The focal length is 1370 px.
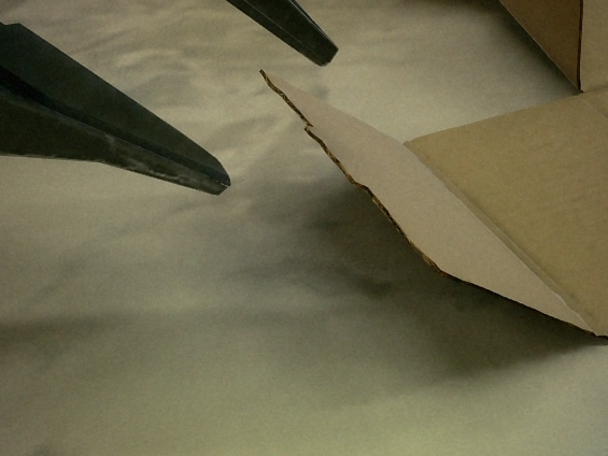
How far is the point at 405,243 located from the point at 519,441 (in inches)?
3.03

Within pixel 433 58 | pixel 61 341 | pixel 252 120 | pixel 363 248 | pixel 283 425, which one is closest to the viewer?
pixel 283 425

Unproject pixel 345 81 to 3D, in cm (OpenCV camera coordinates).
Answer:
(1.3, -4.7, 43.6)

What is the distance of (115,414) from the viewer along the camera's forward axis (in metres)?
0.312

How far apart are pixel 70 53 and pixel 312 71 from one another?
8.1 cm

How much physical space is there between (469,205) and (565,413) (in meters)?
0.080

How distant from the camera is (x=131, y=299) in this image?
34.6 cm

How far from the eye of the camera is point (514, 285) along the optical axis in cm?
32.3

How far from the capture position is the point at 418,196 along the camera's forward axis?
1.133 ft

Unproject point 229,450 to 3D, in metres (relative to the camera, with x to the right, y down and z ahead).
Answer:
(-0.016, 0.049, 0.303)

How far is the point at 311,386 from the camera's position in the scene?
32.0cm

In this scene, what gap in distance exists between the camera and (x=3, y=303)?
1.130 feet

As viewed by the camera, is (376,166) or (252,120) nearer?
(376,166)

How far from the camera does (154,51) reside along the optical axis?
452 mm

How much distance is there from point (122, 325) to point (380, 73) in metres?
0.144

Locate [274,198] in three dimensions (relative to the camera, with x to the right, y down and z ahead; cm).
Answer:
(-0.8, -0.8, 38.2)

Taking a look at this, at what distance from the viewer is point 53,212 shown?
14.83 inches

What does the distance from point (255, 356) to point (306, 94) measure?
0.082 metres

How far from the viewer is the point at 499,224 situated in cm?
37.0

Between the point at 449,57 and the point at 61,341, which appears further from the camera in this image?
the point at 449,57

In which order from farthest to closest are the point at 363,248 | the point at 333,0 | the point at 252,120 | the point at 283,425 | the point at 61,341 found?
1. the point at 333,0
2. the point at 252,120
3. the point at 363,248
4. the point at 61,341
5. the point at 283,425

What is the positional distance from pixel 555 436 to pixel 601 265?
2.51 inches

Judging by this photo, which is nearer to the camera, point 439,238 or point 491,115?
point 439,238
